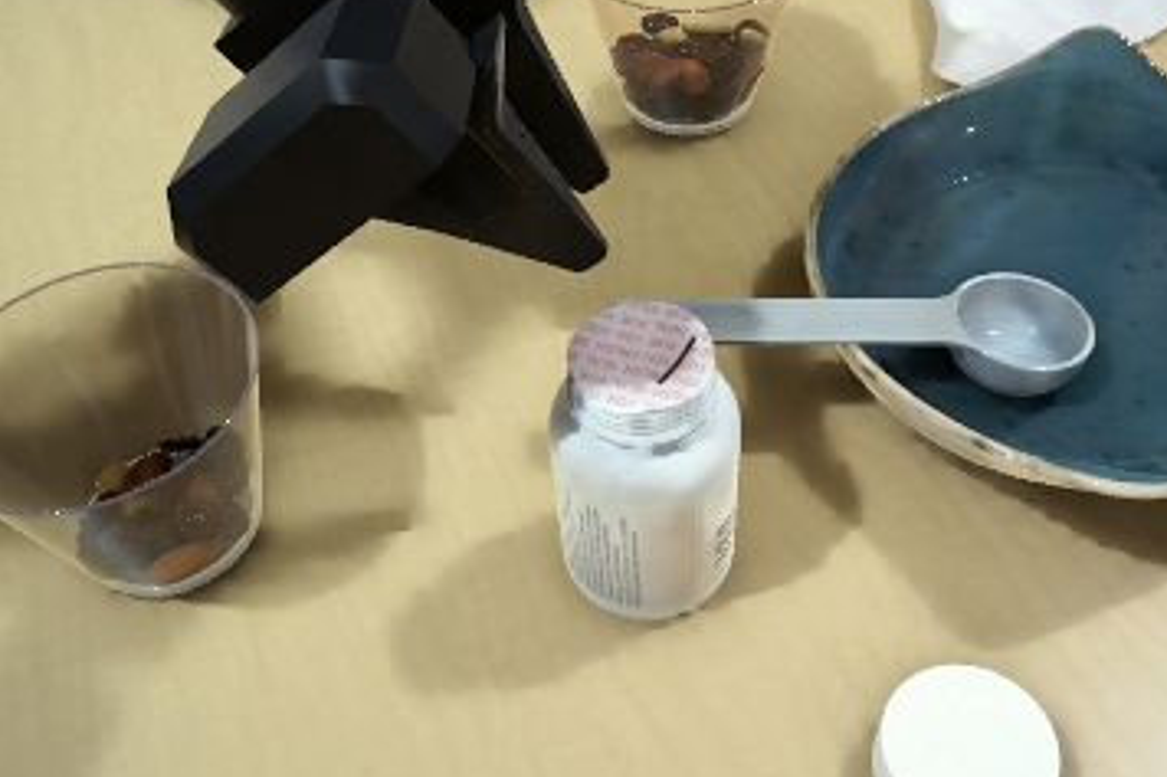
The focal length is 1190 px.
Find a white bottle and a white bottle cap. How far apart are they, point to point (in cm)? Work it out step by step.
White bottle: pixel (614, 411), depth ≈ 28.2 cm
White bottle cap: pixel (968, 765), depth ≈ 29.4 cm
Offset in the image plane ≈ 12.3 cm
Depth offset = 29.4 - 28.2 = 1.2 cm
Distance = sqrt(offset in the image plane^2 + depth offset^2) = sqrt(12.3^2 + 1.2^2) = 12.4 cm
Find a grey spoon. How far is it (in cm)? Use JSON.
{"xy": [1008, 326], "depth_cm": 39.0}
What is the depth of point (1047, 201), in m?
0.43
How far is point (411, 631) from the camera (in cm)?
34.3
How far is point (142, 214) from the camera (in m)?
0.47
